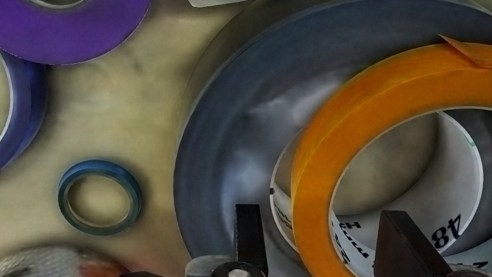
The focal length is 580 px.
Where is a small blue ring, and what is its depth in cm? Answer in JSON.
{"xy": [105, 166], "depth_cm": 26.3}
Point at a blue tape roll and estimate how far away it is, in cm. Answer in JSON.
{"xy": [23, 128], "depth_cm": 24.2}
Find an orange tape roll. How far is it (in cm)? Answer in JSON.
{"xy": [334, 130], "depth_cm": 18.3}
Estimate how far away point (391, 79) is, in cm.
18.1
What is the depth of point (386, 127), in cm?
18.3
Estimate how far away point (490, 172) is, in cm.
21.3
